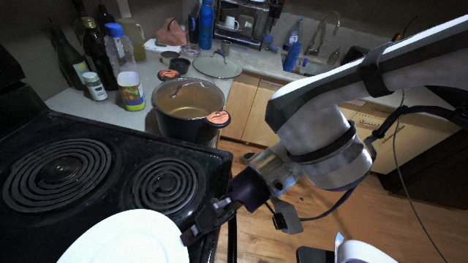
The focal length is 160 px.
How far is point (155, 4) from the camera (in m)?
1.060
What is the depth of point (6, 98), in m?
0.398
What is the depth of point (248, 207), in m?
0.288
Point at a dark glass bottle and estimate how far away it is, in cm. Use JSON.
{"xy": [71, 61], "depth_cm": 57.2}
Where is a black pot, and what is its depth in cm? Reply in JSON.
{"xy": [177, 129], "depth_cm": 48.8}
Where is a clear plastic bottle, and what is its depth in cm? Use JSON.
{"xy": [128, 74], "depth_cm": 51.9}
